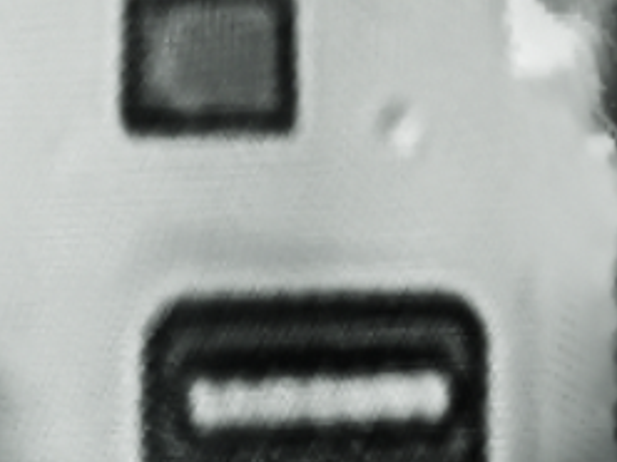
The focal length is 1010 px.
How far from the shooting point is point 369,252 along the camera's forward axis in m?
0.085

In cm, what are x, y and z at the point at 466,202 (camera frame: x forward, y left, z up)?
(8.6, -1.3, 0.2)

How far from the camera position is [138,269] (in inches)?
3.29

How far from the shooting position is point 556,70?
0.088 metres

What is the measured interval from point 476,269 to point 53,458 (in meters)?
0.039

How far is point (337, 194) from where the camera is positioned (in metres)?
0.085

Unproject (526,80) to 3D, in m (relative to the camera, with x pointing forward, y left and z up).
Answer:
(0.087, -0.019, 0.013)

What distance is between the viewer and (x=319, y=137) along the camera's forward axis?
0.281 feet

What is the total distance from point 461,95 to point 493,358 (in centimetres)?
2.3

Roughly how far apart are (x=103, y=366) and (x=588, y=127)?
0.046 meters

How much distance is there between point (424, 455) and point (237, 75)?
0.036 meters

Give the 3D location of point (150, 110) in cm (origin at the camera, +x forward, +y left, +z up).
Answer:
(8.5, 1.3, 1.0)

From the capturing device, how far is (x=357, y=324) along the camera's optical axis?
0.278 ft

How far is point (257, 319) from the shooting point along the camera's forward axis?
8.4 cm

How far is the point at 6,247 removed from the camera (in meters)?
0.083

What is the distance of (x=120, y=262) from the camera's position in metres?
0.084
